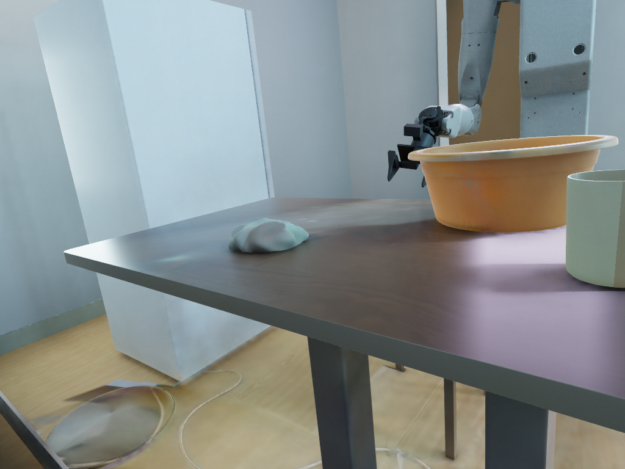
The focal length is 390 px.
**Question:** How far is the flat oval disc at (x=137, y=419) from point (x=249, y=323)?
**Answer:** roughly 0.638 m

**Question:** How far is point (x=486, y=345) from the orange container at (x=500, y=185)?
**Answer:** roughly 0.319 m

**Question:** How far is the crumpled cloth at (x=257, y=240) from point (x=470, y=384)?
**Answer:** roughly 0.386 m

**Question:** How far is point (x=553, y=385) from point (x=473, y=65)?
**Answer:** roughly 1.380 m

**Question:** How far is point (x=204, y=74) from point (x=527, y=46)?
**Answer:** roughly 1.148 m

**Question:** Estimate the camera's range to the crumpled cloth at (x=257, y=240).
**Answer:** roughly 0.598 m

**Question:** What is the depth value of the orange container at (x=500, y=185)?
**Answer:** roughly 0.541 m

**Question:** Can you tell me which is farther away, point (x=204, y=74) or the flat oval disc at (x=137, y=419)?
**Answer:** point (x=204, y=74)

